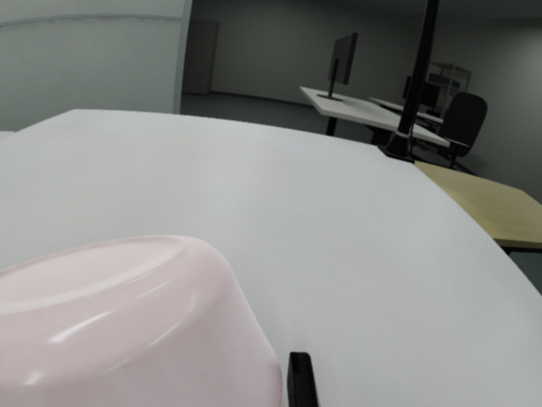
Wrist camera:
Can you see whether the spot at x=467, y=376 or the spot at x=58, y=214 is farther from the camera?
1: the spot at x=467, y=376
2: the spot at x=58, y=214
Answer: 2
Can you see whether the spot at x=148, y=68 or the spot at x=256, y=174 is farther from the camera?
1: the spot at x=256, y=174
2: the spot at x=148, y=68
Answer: 2
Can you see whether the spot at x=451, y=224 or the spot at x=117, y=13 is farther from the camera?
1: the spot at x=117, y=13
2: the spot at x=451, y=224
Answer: 1
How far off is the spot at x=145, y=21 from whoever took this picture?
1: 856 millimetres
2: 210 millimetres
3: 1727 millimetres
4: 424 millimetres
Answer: 1
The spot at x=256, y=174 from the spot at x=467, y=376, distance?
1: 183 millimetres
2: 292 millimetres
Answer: 2
